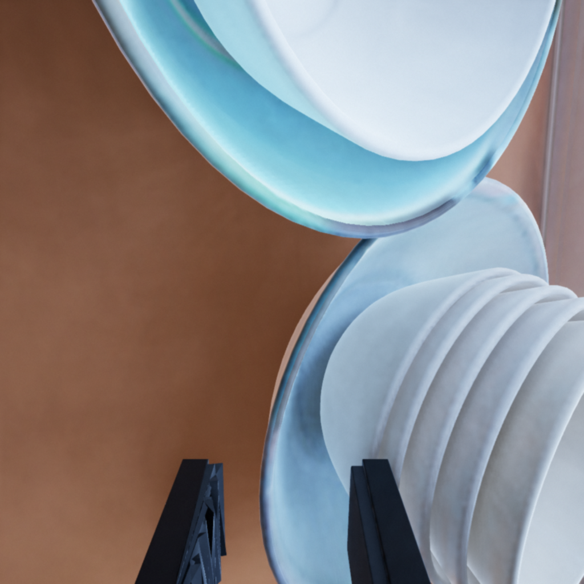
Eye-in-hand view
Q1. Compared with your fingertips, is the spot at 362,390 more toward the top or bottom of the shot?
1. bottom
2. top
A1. 2. top

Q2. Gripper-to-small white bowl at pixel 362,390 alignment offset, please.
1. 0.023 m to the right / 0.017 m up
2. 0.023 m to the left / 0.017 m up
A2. 1. 0.023 m to the right / 0.017 m up

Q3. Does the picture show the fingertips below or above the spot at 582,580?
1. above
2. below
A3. 1. above

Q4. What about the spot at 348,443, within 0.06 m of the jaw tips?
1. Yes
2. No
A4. 1. Yes

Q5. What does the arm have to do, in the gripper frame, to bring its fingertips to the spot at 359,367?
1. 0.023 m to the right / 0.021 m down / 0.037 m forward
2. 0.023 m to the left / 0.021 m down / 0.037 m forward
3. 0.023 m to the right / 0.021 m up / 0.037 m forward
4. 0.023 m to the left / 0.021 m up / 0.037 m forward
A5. 3. 0.023 m to the right / 0.021 m up / 0.037 m forward

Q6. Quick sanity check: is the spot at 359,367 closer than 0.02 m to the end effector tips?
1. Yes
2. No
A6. 2. No

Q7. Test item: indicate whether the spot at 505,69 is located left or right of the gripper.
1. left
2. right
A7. 2. right

